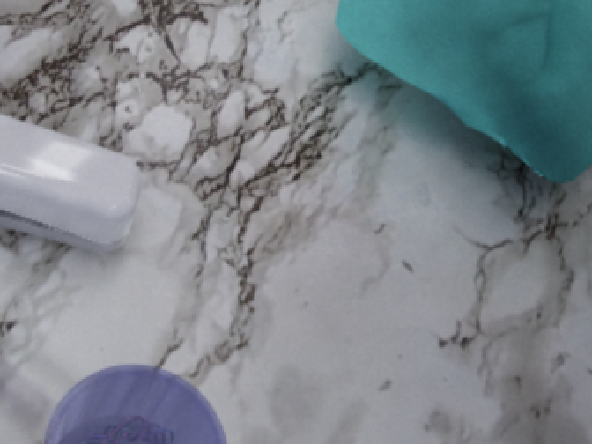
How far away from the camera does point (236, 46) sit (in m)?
0.421

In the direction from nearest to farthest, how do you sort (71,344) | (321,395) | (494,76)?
(71,344) < (321,395) < (494,76)

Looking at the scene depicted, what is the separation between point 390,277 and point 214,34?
137 millimetres

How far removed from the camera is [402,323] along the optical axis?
1.246ft

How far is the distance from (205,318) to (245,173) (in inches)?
2.76

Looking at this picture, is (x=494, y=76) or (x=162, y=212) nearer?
(x=162, y=212)

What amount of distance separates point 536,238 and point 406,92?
9.0 cm

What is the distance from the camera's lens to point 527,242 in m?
0.419

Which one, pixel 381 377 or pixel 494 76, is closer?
pixel 381 377

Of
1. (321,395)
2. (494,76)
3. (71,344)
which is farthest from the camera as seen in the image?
(494,76)

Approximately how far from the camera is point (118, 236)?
0.342m

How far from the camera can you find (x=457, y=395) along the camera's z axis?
1.220 feet

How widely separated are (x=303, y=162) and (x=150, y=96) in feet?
0.238

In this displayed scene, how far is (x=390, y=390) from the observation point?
0.364m

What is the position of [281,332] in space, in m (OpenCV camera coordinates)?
(-0.006, 0.044, 0.361)

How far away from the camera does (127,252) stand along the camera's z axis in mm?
356

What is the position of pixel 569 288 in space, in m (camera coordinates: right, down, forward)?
(0.120, 0.030, 0.415)

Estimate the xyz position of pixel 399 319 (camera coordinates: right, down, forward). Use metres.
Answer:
(0.042, 0.040, 0.380)

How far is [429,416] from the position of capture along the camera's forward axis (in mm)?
364

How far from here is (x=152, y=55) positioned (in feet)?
1.325

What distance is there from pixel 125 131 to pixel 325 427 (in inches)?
5.79

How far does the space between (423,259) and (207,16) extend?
148mm
